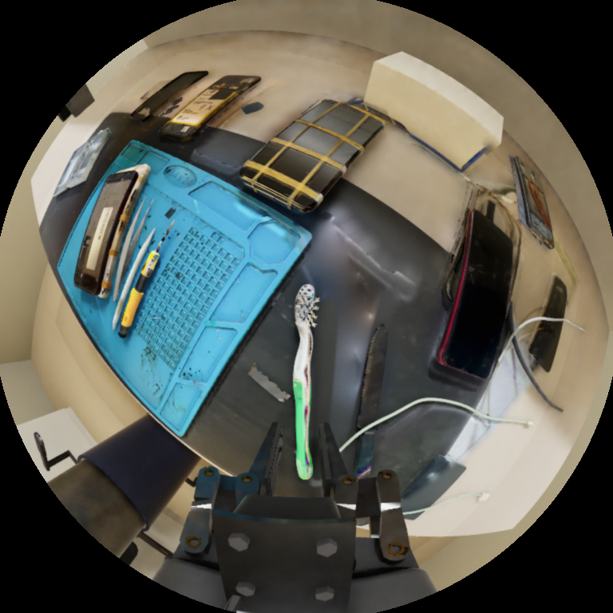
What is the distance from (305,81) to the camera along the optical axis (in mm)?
187

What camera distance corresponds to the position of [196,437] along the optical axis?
0.172 metres

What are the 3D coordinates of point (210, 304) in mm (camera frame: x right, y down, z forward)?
(-83, -2, 174)

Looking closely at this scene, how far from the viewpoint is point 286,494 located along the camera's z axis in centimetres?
16.9

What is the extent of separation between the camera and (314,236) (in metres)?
0.177

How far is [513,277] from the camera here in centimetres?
17.3

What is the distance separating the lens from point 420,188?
181 mm

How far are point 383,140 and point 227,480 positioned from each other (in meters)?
0.317

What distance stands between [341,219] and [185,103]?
31.8cm

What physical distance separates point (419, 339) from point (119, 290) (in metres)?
0.306

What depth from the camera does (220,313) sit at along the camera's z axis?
0.172 meters

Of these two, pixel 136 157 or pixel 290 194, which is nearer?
pixel 290 194

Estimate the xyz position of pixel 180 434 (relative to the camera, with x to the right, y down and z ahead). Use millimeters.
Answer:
(-127, 129, 166)

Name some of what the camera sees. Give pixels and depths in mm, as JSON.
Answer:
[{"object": "green white toothbrush", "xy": [299, 366], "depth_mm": 162}, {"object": "red edged phone", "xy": [492, 268], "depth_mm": 162}]

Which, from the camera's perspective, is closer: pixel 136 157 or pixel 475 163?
pixel 475 163

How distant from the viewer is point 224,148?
0.181 meters

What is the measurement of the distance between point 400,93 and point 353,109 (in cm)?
6.0
